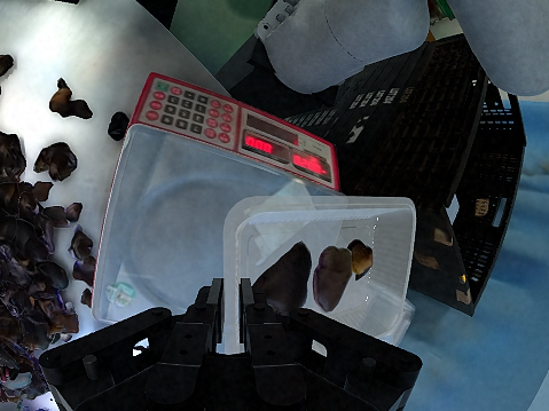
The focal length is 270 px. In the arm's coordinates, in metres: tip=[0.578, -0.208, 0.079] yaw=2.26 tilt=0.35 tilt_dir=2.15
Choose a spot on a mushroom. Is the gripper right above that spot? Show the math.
Mushroom: pixel (9, 191)
Spot straight below the gripper: (186, 237)
Offset right in the image ≈ -0.237 m
Offset up in the image ≈ 0.060 m
Image right, in the arm's axes = (cos(yaw), sin(yaw)) = (cos(2.26), sin(2.26)) = (-0.636, 0.772)
Image up, in the arm's axes = (-sin(yaw), cos(yaw)) = (-0.772, -0.636)
Move = offset right × image right + offset up × image up = -0.237 × (-0.636, 0.772) + 0.060 × (-0.772, -0.636) = (0.104, -0.221) m
Target = tip + move = (0.578, -0.208) + (0.104, -0.221) = (0.682, -0.429) m
Distance to move = √(0.104² + (-0.221)²) = 0.244 m
Lined up (within 0.02 m)? 0.244 ≥ 0.02, so no
